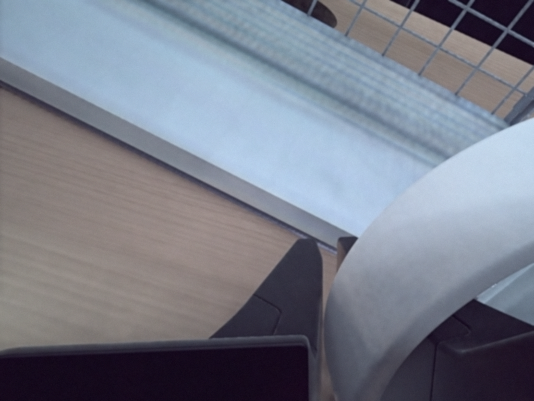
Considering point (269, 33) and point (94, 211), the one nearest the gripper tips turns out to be point (94, 211).
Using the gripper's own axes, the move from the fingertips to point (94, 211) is 0.070 meters to the left, 0.010 meters down and 0.054 meters forward.
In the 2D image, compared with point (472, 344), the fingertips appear higher.
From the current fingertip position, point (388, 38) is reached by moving 0.078 meters to the right, 0.031 meters up and 0.277 meters forward.
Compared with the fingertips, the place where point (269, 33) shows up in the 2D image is higher.
